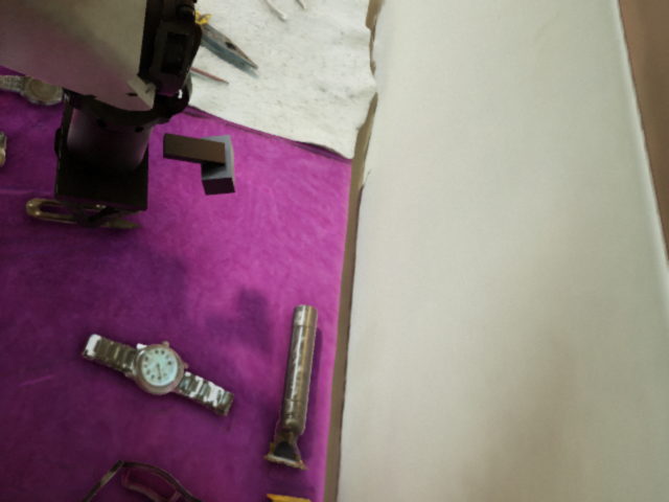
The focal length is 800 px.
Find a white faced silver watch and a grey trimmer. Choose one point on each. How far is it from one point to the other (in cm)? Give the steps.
White faced silver watch: pixel (168, 375), depth ~ 64.7 cm
Grey trimmer: pixel (298, 384), depth ~ 67.7 cm
Difference in the image plane ~ 10.4 cm
Depth difference = 67.7 - 64.7 = 3.0 cm
Straight-line distance = sqrt(difference in the image plane**2 + depth difference**2) = sqrt(10.4**2 + 3.0**2) = 10.8 cm
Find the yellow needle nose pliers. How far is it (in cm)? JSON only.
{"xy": [226, 49], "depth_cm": 85.0}
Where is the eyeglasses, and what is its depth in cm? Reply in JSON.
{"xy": [152, 482], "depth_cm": 59.4}
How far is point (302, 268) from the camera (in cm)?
76.8
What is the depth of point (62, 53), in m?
0.430
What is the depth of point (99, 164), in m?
0.591
